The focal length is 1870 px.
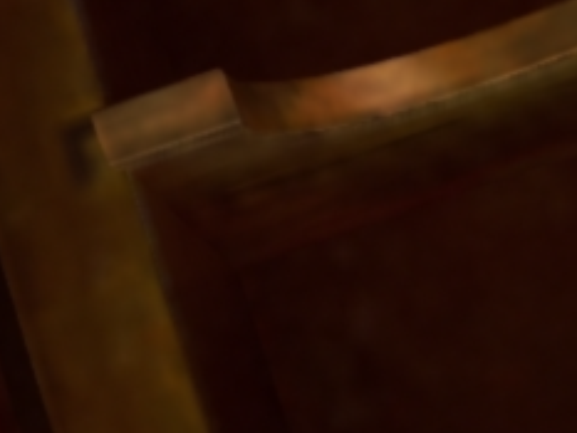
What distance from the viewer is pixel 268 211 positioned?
0.318 m

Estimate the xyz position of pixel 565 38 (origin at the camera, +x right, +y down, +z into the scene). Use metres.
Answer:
(0.041, -0.026, 0.271)

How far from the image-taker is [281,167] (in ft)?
0.921

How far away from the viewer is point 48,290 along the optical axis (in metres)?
0.244

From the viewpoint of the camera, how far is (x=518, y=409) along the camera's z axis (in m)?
0.369

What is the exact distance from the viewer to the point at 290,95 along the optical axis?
10.32 inches

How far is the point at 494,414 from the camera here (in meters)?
0.370

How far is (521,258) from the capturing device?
37.3 cm

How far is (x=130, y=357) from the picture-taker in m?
0.242

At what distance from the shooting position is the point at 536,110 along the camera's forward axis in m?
0.307
